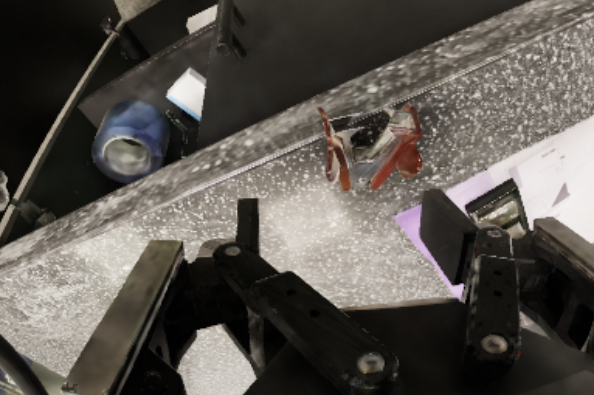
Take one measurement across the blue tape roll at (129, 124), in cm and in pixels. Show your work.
True size ≈ 13.0 cm
Edge pixels: (119, 180), (145, 102)
Apparent size = √((145 − 119)² + (180 − 102)²) = 82 px
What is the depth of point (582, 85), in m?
0.19
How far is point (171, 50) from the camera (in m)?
0.58
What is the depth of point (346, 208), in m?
0.25
